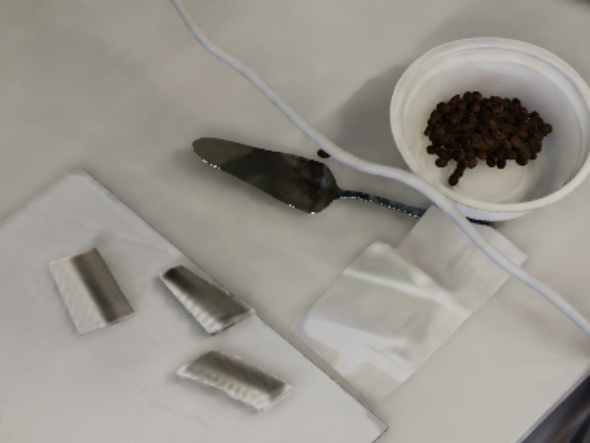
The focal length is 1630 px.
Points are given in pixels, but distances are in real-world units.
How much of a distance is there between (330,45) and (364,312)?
9.54 inches

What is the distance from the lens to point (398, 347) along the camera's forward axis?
1135 mm

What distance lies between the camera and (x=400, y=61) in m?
1.278

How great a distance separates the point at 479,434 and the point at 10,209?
14.69 inches

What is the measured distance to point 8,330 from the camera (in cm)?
112.1

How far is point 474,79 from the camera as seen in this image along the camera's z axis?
123.6cm

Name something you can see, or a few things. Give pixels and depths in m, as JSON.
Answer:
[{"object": "translucent white sheet", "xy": [373, 324], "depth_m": 1.144}, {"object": "white bowl", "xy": [514, 188], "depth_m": 1.214}]

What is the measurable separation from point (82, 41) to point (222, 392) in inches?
12.81

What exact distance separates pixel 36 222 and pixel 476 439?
1.144 feet

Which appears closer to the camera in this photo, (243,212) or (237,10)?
(243,212)

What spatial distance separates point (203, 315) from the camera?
1.127 meters

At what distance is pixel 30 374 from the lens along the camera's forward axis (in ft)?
3.621

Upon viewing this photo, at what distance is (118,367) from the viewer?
111.0 centimetres

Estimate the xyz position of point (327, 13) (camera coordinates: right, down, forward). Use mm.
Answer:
(26, -164, 1301)

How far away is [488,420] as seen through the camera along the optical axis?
111.0 cm

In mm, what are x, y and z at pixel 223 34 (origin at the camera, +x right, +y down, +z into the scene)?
(-56, -145, 1282)
